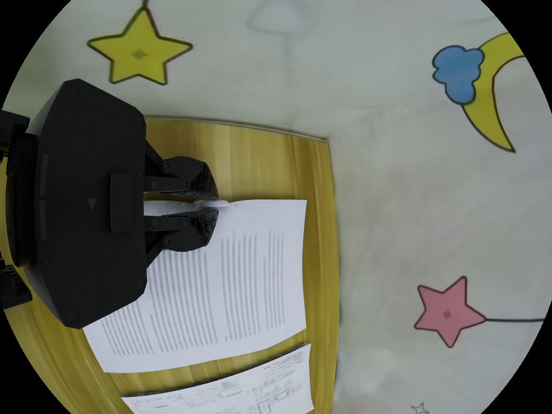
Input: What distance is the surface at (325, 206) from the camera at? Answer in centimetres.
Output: From where the picture was taken, the surface at (325, 206) is about 32.5 cm away.
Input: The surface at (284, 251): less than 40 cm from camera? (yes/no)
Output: Yes
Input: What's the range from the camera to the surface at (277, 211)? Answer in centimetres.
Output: The depth of the surface at (277, 211) is 24.4 cm.
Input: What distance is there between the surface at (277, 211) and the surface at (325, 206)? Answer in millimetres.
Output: Measured point to point, the surface at (277, 211) and the surface at (325, 206) are 113 mm apart.
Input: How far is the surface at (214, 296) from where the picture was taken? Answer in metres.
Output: The surface at (214, 296) has a depth from the camera of 0.207 m.
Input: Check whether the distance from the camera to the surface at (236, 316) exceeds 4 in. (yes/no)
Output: Yes
